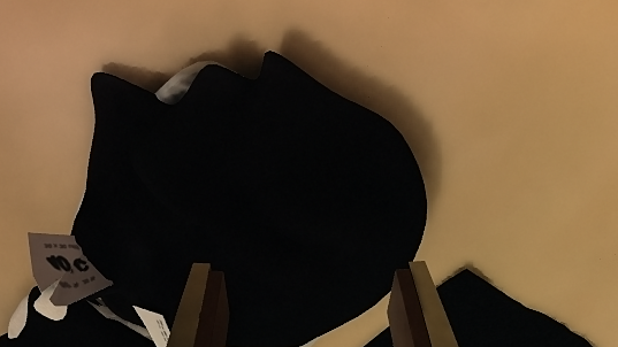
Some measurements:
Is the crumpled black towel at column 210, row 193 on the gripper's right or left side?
Left
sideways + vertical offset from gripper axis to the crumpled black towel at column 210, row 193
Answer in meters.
Left: 0.04 meters, down: 0.04 meters
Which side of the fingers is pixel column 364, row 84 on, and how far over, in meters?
Right: 0.03 meters
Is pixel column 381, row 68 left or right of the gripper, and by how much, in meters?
Right: 0.04 meters
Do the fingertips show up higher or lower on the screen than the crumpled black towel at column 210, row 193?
Lower
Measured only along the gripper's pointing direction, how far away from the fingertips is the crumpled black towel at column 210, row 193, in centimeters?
10 centimeters
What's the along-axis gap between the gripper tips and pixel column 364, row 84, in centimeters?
15 centimeters
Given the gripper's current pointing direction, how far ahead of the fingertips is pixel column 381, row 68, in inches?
6 inches
